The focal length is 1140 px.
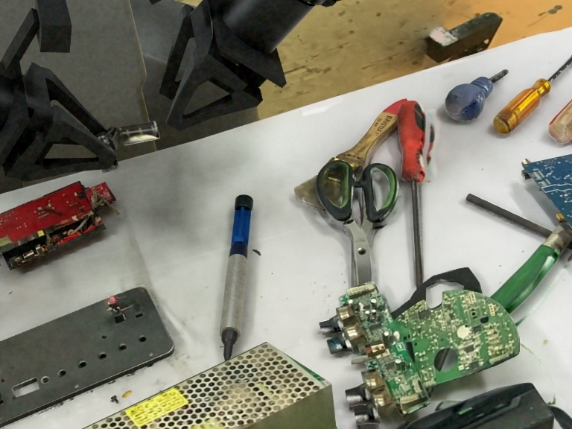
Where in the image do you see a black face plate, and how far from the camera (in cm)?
(80, 339), 96.2 cm

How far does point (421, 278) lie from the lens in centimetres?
97.4

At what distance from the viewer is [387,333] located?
2.984ft

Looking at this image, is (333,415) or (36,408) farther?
(36,408)

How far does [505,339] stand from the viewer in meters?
0.870

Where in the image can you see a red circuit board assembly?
(19, 240)

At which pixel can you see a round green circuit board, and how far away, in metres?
[469,322], 0.894 metres

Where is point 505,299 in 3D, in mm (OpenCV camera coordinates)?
(179, 69, 927)

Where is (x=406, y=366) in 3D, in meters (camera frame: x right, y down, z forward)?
(0.094, 0.119, 0.890)

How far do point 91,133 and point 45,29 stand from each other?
107 mm

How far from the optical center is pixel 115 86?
1299mm

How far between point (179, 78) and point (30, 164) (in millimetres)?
666

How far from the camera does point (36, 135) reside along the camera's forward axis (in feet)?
2.896

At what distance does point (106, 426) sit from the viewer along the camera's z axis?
0.790m

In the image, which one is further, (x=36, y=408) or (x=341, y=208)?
(x=341, y=208)

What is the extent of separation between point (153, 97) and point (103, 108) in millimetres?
236

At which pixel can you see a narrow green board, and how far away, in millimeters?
[362,307], 949 millimeters

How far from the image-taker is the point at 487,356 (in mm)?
870

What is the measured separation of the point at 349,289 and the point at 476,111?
255 millimetres

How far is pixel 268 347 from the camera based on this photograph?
85.1 centimetres

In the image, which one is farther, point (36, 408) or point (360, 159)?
point (360, 159)
